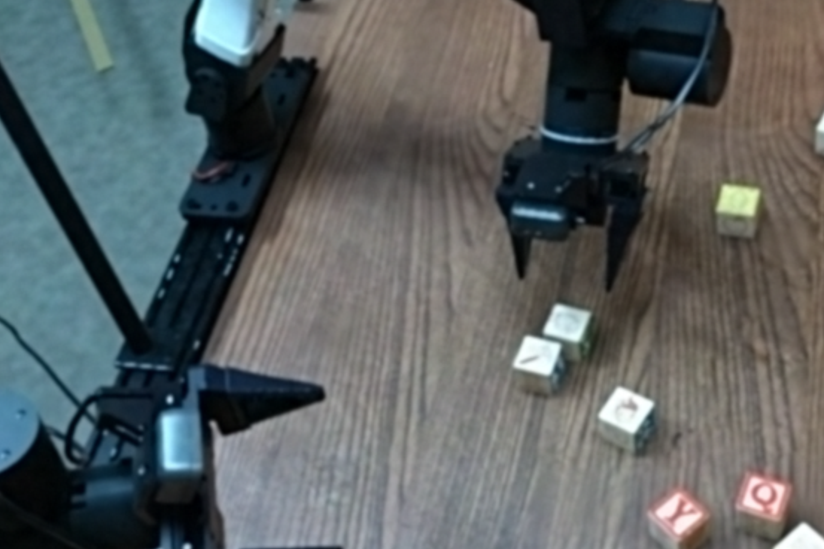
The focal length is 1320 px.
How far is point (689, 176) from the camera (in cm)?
116.8
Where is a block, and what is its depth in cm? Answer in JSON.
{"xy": [632, 419], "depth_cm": 96.8}
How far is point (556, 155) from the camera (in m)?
0.955
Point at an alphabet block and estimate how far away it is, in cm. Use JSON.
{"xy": [756, 502], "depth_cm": 90.5}
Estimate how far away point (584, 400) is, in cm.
102.5
